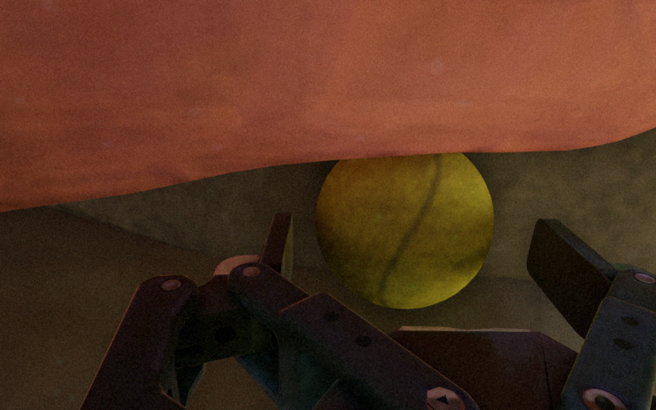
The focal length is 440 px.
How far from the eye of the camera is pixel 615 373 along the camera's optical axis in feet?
0.249

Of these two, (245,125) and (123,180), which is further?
(123,180)

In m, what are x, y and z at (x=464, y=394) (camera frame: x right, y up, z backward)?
(0.022, -0.031, -0.071)

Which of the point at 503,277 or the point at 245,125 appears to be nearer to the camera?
the point at 245,125

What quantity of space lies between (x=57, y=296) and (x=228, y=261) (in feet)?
0.388

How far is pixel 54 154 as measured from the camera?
3.37 inches

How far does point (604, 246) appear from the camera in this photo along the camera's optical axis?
17.8cm

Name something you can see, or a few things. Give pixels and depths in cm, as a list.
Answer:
- tennis ball (377, 203): 13.5 cm

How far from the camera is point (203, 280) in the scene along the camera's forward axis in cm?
21.0

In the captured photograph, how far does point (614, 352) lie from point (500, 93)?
5.2cm

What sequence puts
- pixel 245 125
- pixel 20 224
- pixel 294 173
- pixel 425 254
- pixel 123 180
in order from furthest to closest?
pixel 20 224
pixel 294 173
pixel 425 254
pixel 123 180
pixel 245 125

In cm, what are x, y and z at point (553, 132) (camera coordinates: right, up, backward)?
(5.1, 1.7, -10.0)

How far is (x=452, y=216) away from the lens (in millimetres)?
134

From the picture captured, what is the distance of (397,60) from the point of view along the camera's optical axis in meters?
0.072

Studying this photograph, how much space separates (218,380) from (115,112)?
0.414 ft

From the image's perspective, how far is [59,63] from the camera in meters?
0.069

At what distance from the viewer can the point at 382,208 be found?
13.4 centimetres

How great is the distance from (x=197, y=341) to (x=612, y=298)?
0.096m
